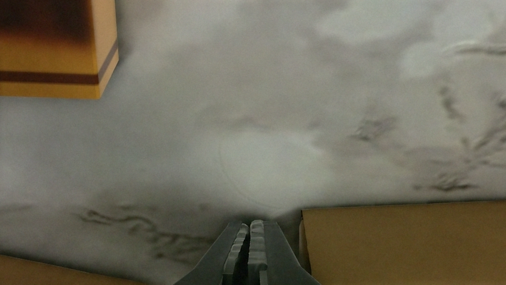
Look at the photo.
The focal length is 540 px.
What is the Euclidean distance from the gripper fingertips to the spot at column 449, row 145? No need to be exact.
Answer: 5 cm
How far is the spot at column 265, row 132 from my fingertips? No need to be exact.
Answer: 2 cm
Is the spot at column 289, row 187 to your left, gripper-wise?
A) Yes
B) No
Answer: B
